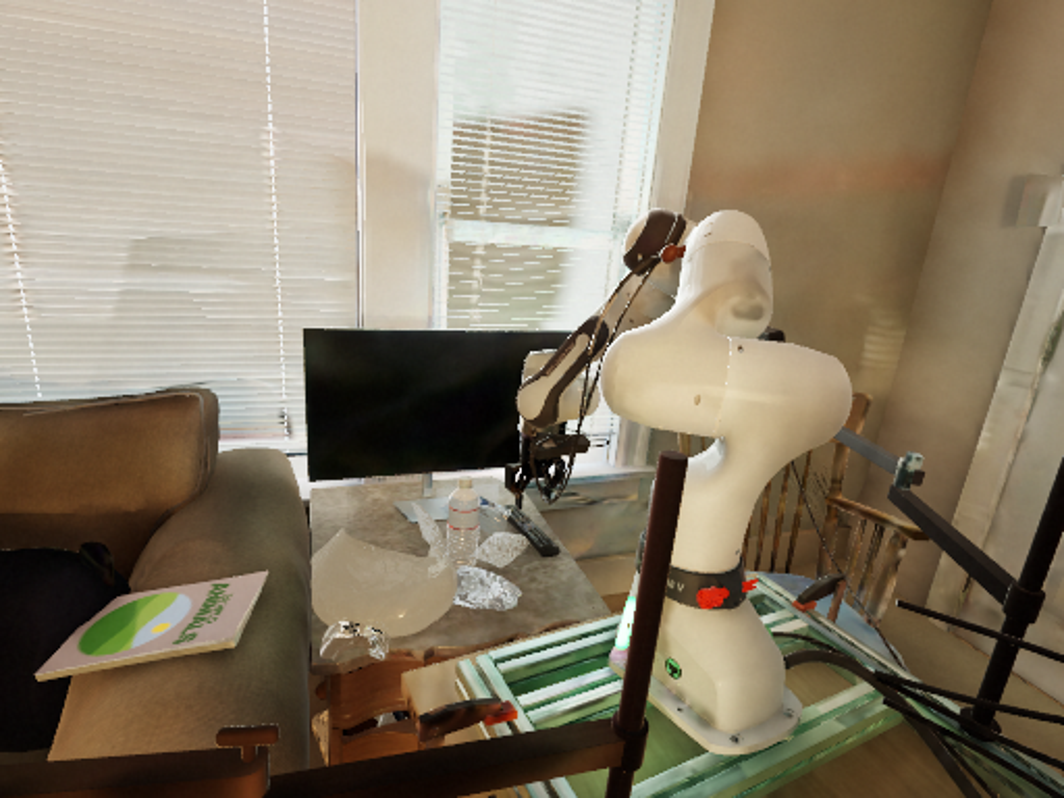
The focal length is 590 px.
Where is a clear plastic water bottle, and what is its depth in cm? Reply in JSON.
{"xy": [468, 522], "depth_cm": 115.9}
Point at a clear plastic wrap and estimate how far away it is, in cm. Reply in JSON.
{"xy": [360, 634], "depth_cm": 91.0}
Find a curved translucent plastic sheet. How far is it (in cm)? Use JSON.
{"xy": [410, 580], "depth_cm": 102.2}
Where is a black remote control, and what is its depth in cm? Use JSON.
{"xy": [535, 541], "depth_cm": 129.3}
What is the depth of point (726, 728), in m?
0.597
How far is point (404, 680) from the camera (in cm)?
69.7
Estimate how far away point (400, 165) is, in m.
1.422
